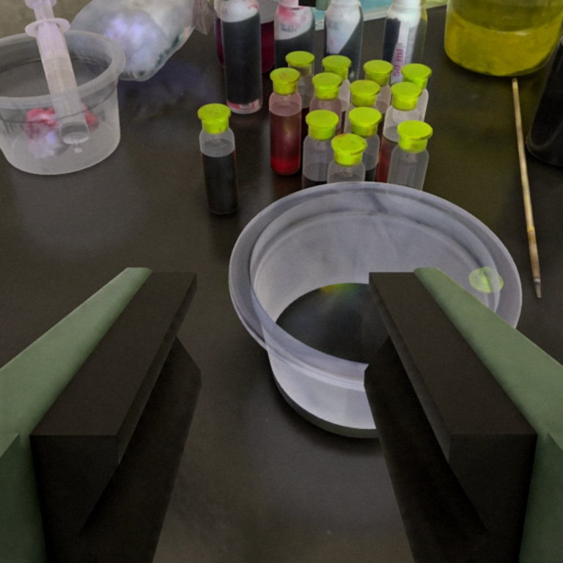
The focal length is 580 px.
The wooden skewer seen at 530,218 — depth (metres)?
0.314 metres

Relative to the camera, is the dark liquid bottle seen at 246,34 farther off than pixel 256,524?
Yes

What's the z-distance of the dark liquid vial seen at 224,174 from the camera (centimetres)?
30.3 centimetres

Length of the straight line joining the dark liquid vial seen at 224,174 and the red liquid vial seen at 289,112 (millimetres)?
53 millimetres

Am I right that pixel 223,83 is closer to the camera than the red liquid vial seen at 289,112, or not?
No

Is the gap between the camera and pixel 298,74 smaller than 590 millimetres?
Yes

